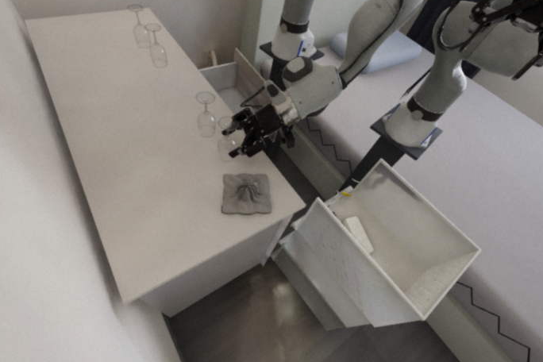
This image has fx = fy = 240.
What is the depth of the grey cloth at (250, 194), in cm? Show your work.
Physical size ≈ 13.1 cm
Edges: (223, 194), (269, 194)
Apparent size = 269 − 223 = 46 px
Distance = focal length × physical size ÷ apparent size = 240 × 13.1 ÷ 46 = 68.3 cm
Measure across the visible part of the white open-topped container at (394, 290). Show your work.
Physical size ≈ 40.1 cm
Edges: (343, 287), (427, 200)
Apparent size = √((427 − 343)² + (287 − 200)²) = 121 px
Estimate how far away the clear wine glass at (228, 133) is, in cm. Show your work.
Physical size ≈ 13.5 cm
Edges: (228, 115), (228, 161)
Apparent size = 161 − 115 = 46 px
Distance = focal length × physical size ÷ apparent size = 240 × 13.5 ÷ 46 = 70.4 cm
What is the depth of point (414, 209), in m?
0.845
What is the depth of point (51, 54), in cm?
87.5
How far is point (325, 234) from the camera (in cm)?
78.7
